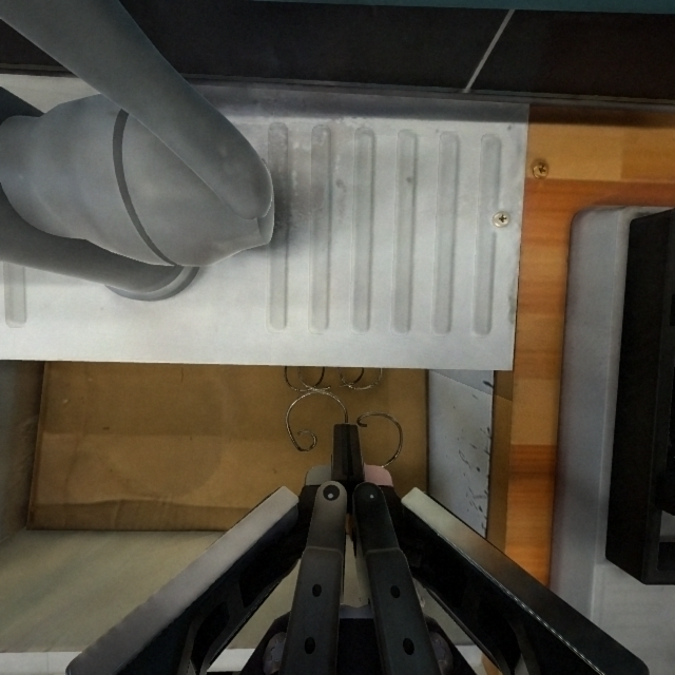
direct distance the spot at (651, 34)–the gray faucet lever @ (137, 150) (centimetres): 15.8
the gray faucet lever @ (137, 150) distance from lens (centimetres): 4.1
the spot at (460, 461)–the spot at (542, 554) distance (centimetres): 4.9
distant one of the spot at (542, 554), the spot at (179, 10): spot at (542, 554)
